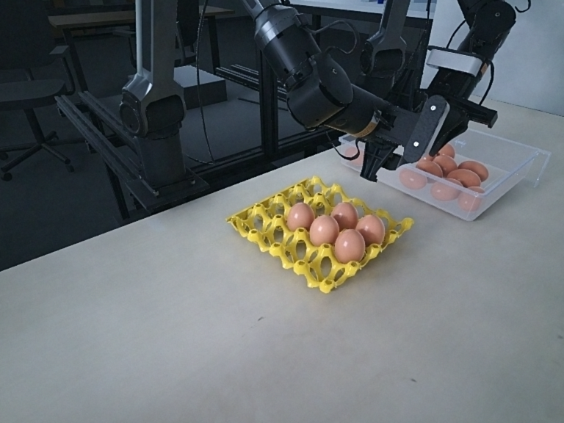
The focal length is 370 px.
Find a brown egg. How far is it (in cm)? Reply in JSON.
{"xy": [351, 251], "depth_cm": 48.7}
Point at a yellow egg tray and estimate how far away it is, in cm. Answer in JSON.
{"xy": [324, 284], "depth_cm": 45.0}
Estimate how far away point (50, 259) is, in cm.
56.0
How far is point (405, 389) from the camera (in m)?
0.39
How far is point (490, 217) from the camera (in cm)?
64.0
